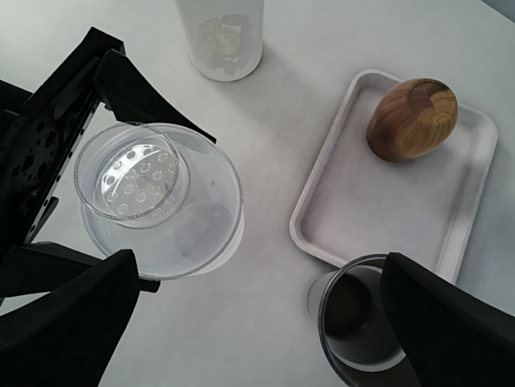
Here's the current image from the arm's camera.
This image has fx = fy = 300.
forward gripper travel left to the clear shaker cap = 0.7 inches
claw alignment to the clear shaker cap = 1.2 inches to the left / 0.8 inches up
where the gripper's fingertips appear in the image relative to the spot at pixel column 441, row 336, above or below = above
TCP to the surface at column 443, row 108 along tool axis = 7.4 inches
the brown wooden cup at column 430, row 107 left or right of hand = right
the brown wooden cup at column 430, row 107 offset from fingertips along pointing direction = 7.5 inches
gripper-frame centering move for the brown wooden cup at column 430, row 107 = 6.4 inches to the right / 1.9 inches up
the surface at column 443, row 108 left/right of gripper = right
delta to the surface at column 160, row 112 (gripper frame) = 2.3 inches to the left / 2.1 inches up / 3.1 inches forward
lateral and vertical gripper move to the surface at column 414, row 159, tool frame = 7.3 inches to the right / 0.7 inches down
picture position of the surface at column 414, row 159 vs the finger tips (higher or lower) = higher
